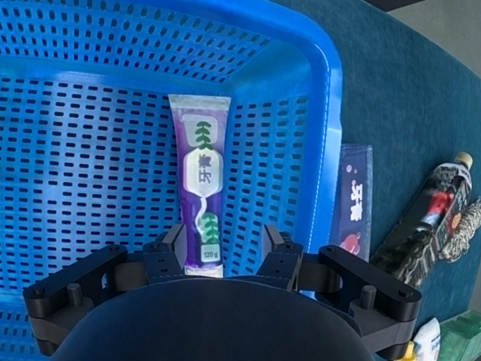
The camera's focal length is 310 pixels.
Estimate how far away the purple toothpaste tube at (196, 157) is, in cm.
24.5
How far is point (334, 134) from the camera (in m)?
0.187
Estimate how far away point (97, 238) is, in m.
0.229
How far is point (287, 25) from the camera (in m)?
0.167
